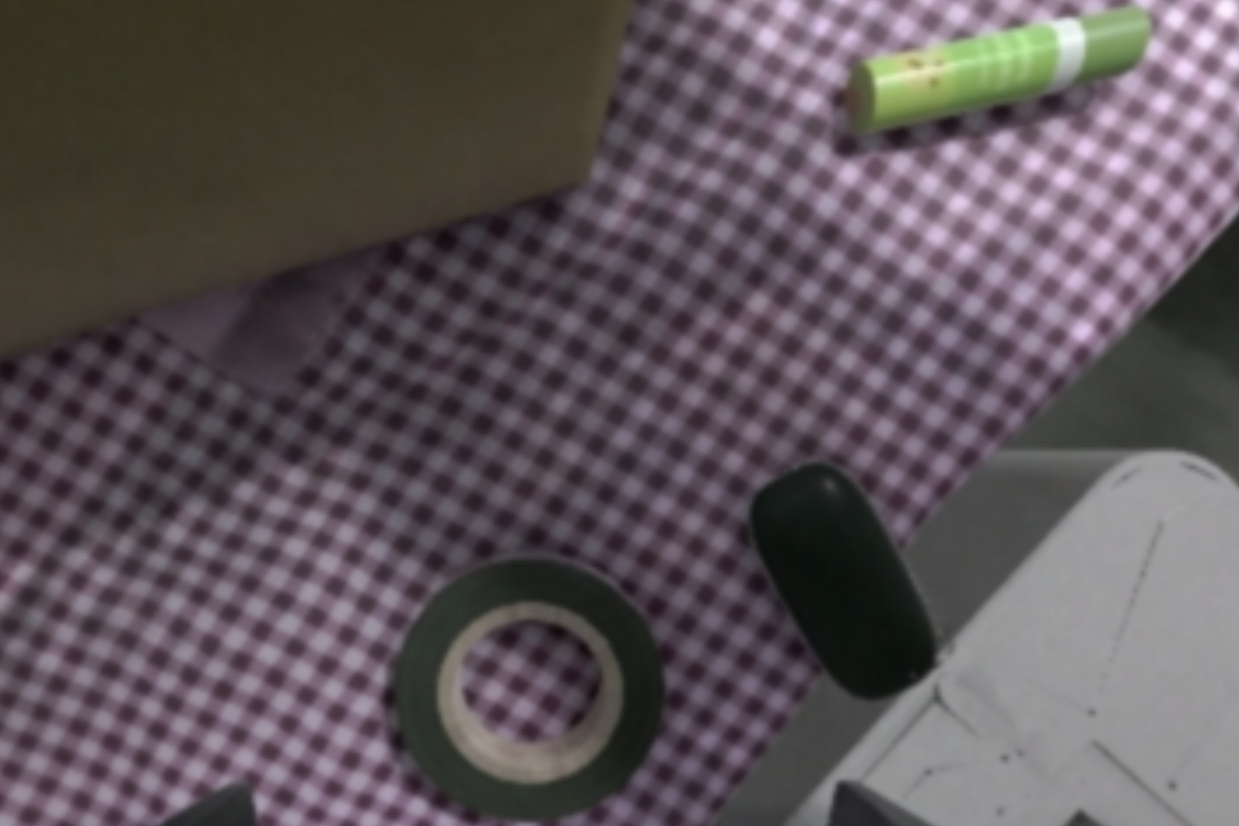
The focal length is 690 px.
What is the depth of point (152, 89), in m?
0.084
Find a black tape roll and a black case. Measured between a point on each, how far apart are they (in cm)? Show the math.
Black tape roll: pixel (516, 789), depth ~ 16.4 cm
Black case: pixel (799, 509), depth ~ 16.0 cm
Offset in the image plane ~ 9.3 cm
Depth offset = 16.4 - 16.0 = 0.4 cm
Distance = sqrt(offset in the image plane**2 + depth offset**2) = sqrt(9.3**2 + 0.4**2) = 9.3 cm
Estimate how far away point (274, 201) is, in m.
0.127
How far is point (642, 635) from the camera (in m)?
0.161
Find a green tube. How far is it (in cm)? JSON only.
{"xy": [1111, 57], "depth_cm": 15.3}
